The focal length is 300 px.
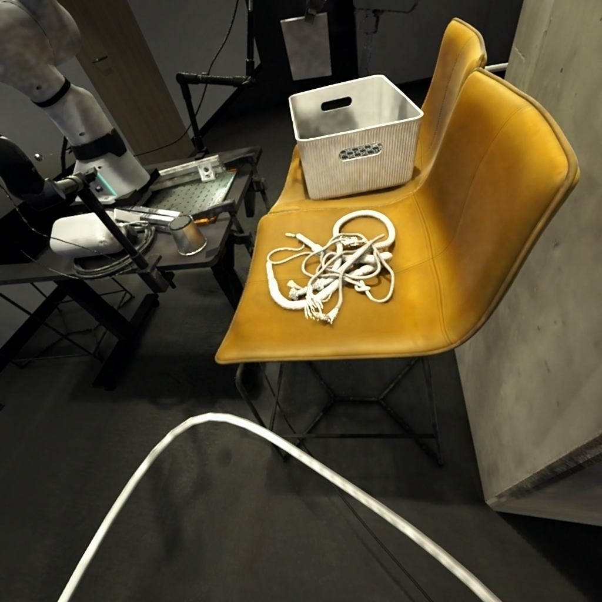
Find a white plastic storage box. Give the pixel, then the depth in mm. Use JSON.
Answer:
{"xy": [317, 139], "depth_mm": 673}

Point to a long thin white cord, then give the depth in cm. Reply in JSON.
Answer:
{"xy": [345, 277], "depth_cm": 59.9}

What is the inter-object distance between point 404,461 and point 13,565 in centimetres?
140.9

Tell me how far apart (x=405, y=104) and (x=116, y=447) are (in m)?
1.597

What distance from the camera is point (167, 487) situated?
3.618 feet

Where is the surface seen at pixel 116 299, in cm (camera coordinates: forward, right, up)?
(191.0, -118.3, 0.9)

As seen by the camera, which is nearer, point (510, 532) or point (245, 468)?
point (510, 532)

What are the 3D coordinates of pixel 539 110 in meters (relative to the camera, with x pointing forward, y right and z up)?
(0.355, 0.285, 0.228)

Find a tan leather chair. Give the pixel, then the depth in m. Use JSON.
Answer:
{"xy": [496, 167], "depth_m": 0.391}

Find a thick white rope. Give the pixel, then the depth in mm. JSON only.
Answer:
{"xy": [271, 280], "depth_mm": 647}

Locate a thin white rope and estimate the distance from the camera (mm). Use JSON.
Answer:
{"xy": [340, 300], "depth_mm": 582}

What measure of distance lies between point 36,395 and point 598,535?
2.273 metres

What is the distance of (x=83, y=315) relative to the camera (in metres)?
1.874

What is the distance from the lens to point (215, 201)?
2.690ft

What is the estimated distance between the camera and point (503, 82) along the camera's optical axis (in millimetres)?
425

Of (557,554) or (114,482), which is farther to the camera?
(114,482)

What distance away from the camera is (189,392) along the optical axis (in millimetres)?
1348

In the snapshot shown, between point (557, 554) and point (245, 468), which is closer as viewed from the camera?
point (557, 554)

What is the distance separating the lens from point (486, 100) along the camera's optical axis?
0.435 meters

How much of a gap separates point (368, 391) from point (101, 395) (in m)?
1.263

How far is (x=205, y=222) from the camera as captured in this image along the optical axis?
0.755 meters

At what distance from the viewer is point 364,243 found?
685 millimetres
